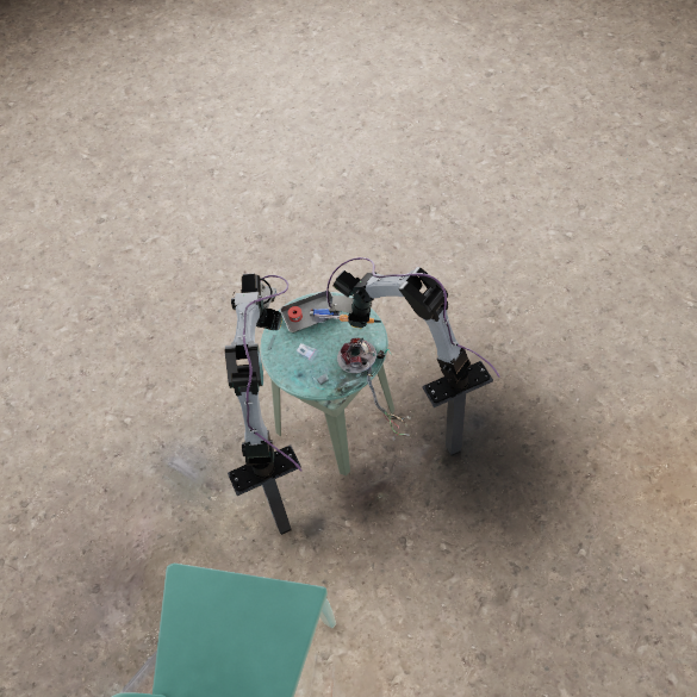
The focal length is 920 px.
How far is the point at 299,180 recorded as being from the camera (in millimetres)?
4030

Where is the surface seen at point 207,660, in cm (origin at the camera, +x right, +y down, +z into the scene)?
(-38.7, 86.0, 253.6)

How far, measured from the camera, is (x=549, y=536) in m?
3.091

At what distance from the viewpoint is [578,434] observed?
3.285 m

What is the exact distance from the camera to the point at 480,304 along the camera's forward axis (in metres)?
3.614

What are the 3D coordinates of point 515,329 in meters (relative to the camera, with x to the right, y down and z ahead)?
(0.646, -0.074, 3.540)

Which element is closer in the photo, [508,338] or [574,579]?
[574,579]

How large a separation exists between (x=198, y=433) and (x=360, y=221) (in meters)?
1.155

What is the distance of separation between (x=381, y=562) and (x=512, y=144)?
199.5cm

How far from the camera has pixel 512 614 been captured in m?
2.963

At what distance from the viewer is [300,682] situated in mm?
2898

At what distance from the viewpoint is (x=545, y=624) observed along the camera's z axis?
2938 millimetres

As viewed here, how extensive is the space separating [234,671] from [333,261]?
1.788 metres

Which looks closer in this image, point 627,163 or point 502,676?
point 502,676

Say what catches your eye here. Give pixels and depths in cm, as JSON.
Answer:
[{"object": "teal chair", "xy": [222, 639], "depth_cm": 256.4}, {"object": "stator plate", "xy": [368, 358], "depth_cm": 292.7}]

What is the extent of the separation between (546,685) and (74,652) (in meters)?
1.513

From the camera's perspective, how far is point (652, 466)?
3201 millimetres

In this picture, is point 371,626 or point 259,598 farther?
point 371,626
